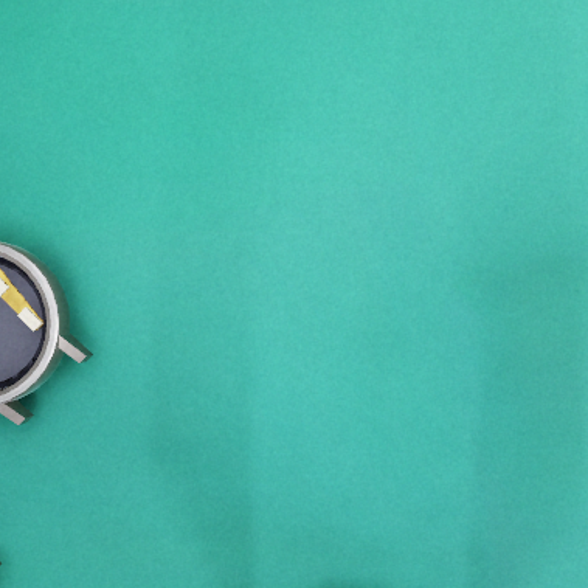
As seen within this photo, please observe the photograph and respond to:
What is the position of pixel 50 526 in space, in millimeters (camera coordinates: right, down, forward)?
(-66, 65, 154)

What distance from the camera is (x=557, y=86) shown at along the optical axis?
0.14 m

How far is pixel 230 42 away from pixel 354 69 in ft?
0.12

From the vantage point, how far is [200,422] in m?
0.15

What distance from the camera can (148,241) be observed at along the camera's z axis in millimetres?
152

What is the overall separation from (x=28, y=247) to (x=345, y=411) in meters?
0.10

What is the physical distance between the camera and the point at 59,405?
0.15m

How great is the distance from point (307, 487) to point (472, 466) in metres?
0.04

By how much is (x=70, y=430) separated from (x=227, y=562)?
0.06 meters

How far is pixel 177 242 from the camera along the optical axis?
151 millimetres

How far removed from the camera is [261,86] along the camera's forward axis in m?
0.15

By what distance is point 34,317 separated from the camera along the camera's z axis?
148 millimetres

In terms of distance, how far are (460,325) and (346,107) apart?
0.07 m

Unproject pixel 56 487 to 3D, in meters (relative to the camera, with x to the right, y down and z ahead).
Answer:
(-0.065, 0.054, 0.154)

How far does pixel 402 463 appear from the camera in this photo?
0.14m

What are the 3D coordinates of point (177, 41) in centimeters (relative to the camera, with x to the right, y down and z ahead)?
(-3.1, -7.0, 15.1)

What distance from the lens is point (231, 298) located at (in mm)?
149
